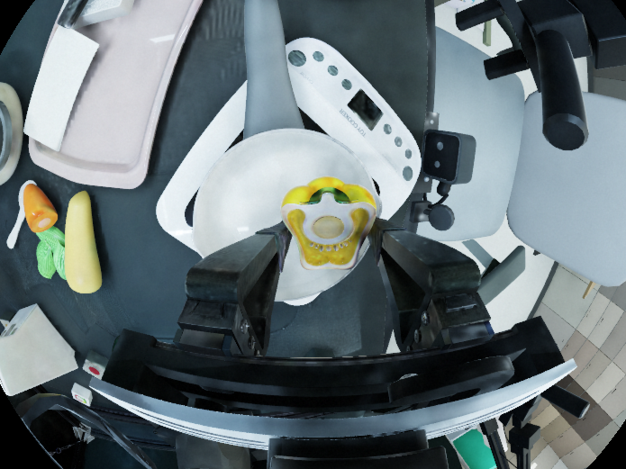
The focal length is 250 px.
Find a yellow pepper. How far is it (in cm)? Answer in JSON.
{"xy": [342, 226], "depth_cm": 12.8}
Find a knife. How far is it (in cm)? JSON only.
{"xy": [52, 137], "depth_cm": 11.5}
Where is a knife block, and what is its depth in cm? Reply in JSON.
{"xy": [72, 350], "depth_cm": 18.7}
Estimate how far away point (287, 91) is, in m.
0.12
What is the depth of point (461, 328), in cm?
6.3
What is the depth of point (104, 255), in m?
0.18
